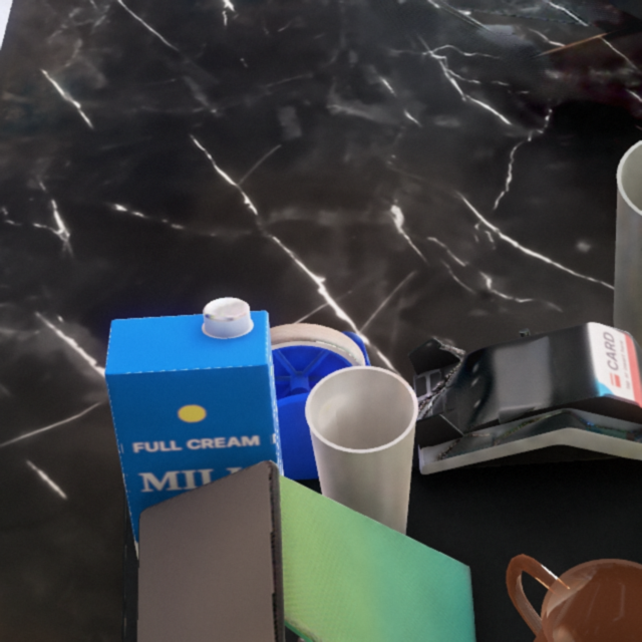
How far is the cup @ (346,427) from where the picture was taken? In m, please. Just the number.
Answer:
1.41
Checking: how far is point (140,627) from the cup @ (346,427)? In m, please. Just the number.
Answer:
0.20
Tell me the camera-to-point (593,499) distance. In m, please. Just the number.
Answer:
1.46
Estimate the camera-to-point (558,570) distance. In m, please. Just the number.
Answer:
1.43
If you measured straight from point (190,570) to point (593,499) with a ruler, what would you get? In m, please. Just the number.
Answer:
0.30
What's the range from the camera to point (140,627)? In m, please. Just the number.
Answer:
1.30
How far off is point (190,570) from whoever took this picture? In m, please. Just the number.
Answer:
1.29
